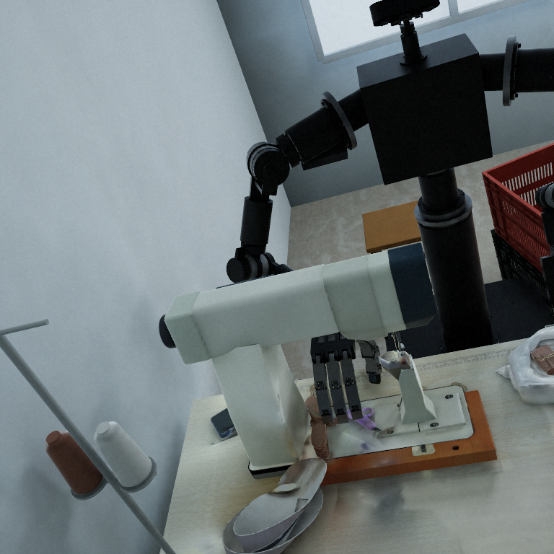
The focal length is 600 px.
From the camera's viewpoint, the farther of pixel column 406, row 333 and the grey shoe uppers @ column 265, row 531 is pixel column 406, row 333.
The camera is separated from the white thread cone @ column 117, row 445 by 1.0 m.
The grey shoe uppers @ column 265, row 531 and the red crate @ column 524, row 229 sit about 1.7 m from each other.
Seen from the camera, of the white plastic bag @ column 531, row 374 and the red crate @ column 524, row 229 the further one is the red crate.
The distance from the camera to the white sewing machine @ column 275, row 415 comes out to 1.3 m.
